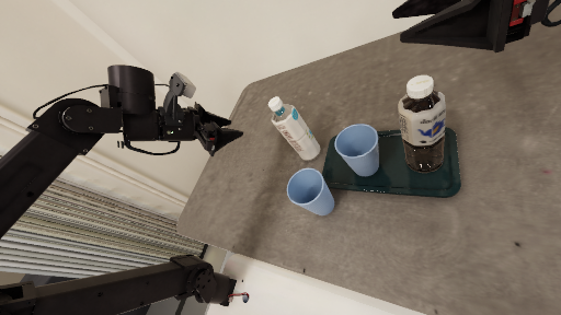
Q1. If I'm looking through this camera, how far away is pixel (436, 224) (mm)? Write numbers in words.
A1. three hundred fifty-six millimetres

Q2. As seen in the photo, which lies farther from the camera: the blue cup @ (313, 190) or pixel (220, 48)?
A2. pixel (220, 48)

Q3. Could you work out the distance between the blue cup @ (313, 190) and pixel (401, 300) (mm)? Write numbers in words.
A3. two hundred forty-nine millimetres

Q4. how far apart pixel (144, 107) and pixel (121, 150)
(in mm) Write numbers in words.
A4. nine hundred eighty-five millimetres

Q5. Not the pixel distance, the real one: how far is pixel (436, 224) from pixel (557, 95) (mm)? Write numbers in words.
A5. three hundred twenty-one millimetres

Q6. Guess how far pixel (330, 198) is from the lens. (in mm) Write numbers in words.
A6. four hundred thirty-four millimetres

